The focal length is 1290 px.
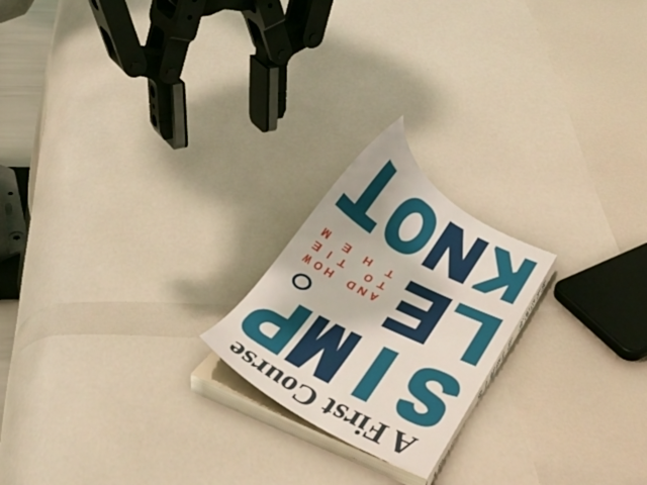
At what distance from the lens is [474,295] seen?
2.505 ft

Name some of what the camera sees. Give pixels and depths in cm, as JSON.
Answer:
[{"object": "white paperback book", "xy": [404, 261], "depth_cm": 77.6}]

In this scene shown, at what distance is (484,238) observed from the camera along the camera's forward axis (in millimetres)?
801

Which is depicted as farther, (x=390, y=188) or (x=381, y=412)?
(x=390, y=188)

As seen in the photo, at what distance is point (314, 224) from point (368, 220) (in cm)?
3.5

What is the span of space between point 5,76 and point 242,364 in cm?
114.0

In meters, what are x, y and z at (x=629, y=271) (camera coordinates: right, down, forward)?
(0.190, 0.018, 0.801)

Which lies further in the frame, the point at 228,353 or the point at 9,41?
the point at 9,41

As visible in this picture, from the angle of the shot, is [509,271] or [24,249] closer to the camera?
[509,271]

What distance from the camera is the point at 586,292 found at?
0.783m

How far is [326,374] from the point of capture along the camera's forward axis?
703mm

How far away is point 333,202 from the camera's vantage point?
781 mm

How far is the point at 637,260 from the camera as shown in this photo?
0.809m

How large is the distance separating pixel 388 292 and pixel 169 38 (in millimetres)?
214

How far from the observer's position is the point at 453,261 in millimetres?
783

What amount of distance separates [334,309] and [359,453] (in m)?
0.100

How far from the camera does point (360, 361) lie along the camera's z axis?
714 millimetres

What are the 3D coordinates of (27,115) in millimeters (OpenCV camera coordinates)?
(-380, -163, 1658)
